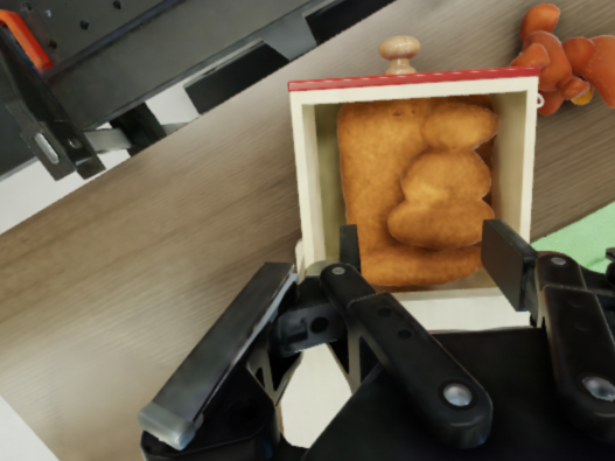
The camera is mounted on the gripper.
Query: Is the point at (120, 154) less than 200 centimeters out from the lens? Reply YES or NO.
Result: YES.
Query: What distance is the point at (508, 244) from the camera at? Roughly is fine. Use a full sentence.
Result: The range from the camera to the point at (508, 244) is 13 centimeters.
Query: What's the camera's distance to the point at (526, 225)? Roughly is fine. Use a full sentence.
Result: The distance between the lens and the point at (526, 225) is 18 centimeters.
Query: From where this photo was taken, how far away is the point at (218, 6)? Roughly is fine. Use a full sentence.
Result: The image puts the point at (218, 6) at a depth of 24 centimeters.
